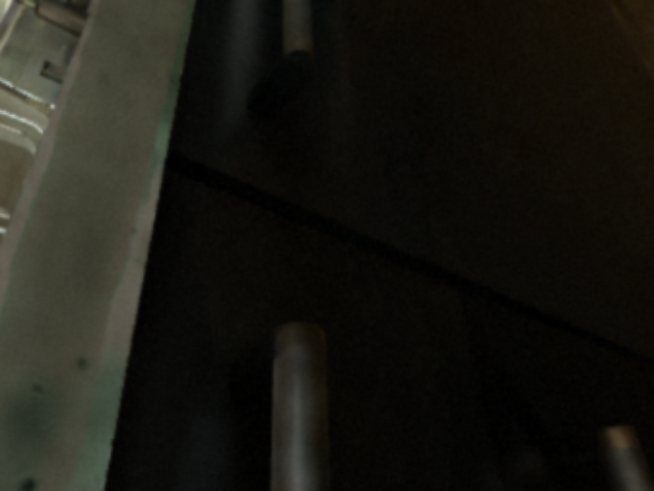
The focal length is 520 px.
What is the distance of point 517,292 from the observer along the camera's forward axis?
286 mm

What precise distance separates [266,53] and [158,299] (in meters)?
0.156

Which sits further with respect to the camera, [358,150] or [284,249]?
[358,150]

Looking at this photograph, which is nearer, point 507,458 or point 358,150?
point 507,458

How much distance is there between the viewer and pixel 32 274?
0.115 metres

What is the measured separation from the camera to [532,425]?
23.6 centimetres

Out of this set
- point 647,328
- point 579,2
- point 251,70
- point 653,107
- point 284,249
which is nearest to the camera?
point 284,249

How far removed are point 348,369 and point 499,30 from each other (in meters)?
0.460

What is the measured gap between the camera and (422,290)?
242mm

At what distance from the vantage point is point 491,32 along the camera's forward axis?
1.707 ft

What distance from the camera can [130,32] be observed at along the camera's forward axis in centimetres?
18.4

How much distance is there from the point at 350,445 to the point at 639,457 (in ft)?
0.386

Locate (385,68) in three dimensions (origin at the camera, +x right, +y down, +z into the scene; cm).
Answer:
(3.2, -10.7, 33.5)

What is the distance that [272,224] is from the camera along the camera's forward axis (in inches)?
8.01

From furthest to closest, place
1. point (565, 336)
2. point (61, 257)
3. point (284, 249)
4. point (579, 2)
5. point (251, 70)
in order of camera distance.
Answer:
1. point (579, 2)
2. point (565, 336)
3. point (251, 70)
4. point (284, 249)
5. point (61, 257)

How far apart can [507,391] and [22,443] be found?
203mm

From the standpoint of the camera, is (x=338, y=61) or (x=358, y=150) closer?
(x=358, y=150)

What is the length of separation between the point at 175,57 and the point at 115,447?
0.455 ft

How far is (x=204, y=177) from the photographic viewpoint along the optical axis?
7.81 inches

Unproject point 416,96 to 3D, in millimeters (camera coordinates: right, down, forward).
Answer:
(52, -92, 341)

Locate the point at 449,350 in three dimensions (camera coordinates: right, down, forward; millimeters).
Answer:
(51, 47, 230)

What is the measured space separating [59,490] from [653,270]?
1.495 feet

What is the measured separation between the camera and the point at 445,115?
352mm
